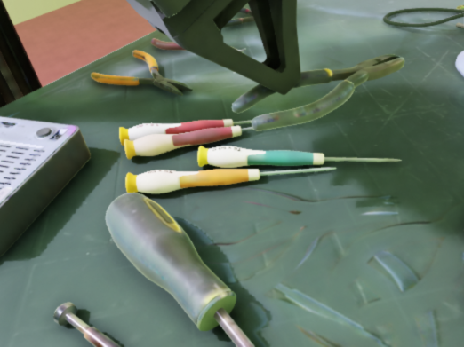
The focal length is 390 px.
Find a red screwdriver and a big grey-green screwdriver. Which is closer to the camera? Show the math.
Red screwdriver: at (166, 142), depth: about 27.6 cm
Big grey-green screwdriver: at (172, 269), depth: about 18.0 cm
Comparison: 18.0 < 27.6
Closer to the camera: big grey-green screwdriver
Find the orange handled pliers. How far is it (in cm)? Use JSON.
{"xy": [132, 81], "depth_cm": 36.2}
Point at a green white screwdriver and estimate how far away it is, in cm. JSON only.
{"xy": [223, 160], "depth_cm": 25.9}
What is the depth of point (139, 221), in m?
0.195
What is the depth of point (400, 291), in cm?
18.9
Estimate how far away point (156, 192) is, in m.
0.246
